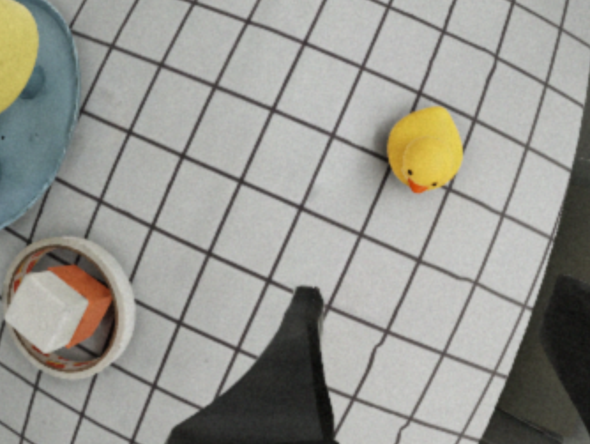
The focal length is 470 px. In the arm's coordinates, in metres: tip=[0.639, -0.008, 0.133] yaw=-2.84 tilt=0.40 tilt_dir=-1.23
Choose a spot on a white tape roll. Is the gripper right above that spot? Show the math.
White tape roll: at (66, 368)
Where the gripper would land: (367, 260)
Gap right in the image ≈ -0.186 m
Gap up in the image ≈ -0.070 m
Image right, in the arm's axes = (cos(yaw), sin(yaw)) = (cos(-2.84), sin(-2.84)) = (-0.955, -0.297)
Image up, in the arm's axes = (-sin(yaw), cos(yaw)) = (0.297, -0.955)
Move = gap right · image right + gap up · image up = -0.186 · (-0.955, -0.297) + (-0.070) · (0.297, -0.955) = (0.157, 0.122) m
Goal = tip + move = (0.639, -0.008) + (0.157, 0.122) = (0.796, 0.114) m
Distance to move = √(0.157² + 0.122²) = 0.199 m
Lined up (within 0.02 m)? 0.199 ≥ 0.02, so no
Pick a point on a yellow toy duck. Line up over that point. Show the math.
Yellow toy duck: at (426, 140)
Where the gripper would land: (367, 260)
Gap right in the image ≈ 0.027 m
Gap up in the image ≈ 0.065 m
Image right, in the arm's axes = (cos(yaw), sin(yaw)) = (cos(-2.84), sin(-2.84)) = (-0.955, -0.297)
Image up, in the arm's axes = (-sin(yaw), cos(yaw)) = (0.297, -0.955)
Move = gap right · image right + gap up · image up = 0.027 · (-0.955, -0.297) + 0.065 · (0.297, -0.955) = (-0.006, -0.070) m
Goal = tip + move = (0.639, -0.008) + (-0.006, -0.070) = (0.633, -0.078) m
Distance to move = √((-0.006)² + (-0.070)²) = 0.070 m
Lined up before the move (within 0.02 m)? 0.070 ≥ 0.02, so no
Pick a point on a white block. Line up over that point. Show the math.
White block: at (37, 312)
Where the gripper would land: (367, 260)
Gap right in the image ≈ -0.176 m
Gap up in the image ≈ -0.025 m
Image right, in the arm's axes = (cos(yaw), sin(yaw)) = (cos(-2.84), sin(-2.84)) = (-0.955, -0.297)
Image up, in the arm's axes = (-sin(yaw), cos(yaw)) = (0.297, -0.955)
Move = gap right · image right + gap up · image up = -0.176 · (-0.955, -0.297) + (-0.025) · (0.297, -0.955) = (0.161, 0.076) m
Goal = tip + move = (0.639, -0.008) + (0.161, 0.076) = (0.800, 0.068) m
Distance to move = √(0.161² + 0.076²) = 0.178 m
Lined up before the move (within 0.02 m)? 0.178 ≥ 0.02, so no
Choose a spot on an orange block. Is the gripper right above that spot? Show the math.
Orange block: at (96, 308)
Where the gripper would land: (367, 260)
Gap right in the image ≈ -0.158 m
Gap up in the image ≈ -0.027 m
Image right, in the arm's axes = (cos(yaw), sin(yaw)) = (cos(-2.84), sin(-2.84)) = (-0.955, -0.297)
Image up, in the arm's axes = (-sin(yaw), cos(yaw)) = (0.297, -0.955)
Move = gap right · image right + gap up · image up = -0.158 · (-0.955, -0.297) + (-0.027) · (0.297, -0.955) = (0.143, 0.073) m
Goal = tip + move = (0.639, -0.008) + (0.143, 0.073) = (0.782, 0.065) m
Distance to move = √(0.143² + 0.073²) = 0.161 m
Lined up (within 0.02 m)? 0.161 ≥ 0.02, so no
